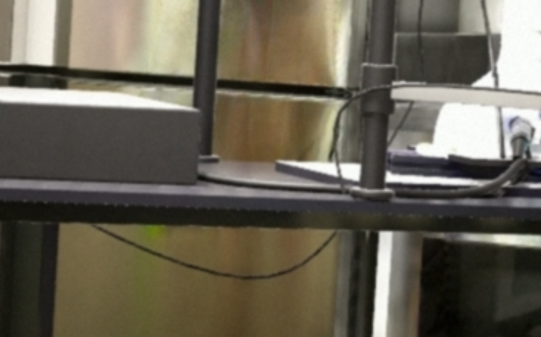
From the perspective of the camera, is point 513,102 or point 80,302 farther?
point 80,302

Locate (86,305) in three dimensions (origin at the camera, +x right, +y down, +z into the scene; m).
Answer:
(-0.262, 0.195, 4.476)

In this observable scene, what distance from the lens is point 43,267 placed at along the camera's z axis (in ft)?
15.010

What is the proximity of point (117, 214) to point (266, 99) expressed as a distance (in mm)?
664

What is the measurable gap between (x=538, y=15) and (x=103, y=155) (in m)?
0.631

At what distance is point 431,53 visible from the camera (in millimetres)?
4678

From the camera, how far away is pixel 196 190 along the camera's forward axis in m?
3.584

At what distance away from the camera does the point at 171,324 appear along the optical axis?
4.449 meters

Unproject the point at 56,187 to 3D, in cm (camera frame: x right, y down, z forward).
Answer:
(-23.8, 2.1, 349.6)

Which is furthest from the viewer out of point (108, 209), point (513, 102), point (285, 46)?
point (285, 46)

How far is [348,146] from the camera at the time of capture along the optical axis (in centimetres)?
441.1

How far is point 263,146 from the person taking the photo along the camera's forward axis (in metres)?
4.410

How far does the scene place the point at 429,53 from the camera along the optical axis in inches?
183.83

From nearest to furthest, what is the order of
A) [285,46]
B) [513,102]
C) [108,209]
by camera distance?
[513,102] → [108,209] → [285,46]

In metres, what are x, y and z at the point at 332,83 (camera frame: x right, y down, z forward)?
(0.086, -0.119, 4.389)

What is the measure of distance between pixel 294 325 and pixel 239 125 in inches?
11.48

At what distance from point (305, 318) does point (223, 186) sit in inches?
30.02

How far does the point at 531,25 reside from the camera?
12.850 feet

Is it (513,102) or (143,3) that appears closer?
(513,102)

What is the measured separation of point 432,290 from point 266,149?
14.54 inches

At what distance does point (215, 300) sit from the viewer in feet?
14.547

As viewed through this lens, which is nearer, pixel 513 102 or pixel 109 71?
pixel 513 102

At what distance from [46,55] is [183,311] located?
1.410 feet
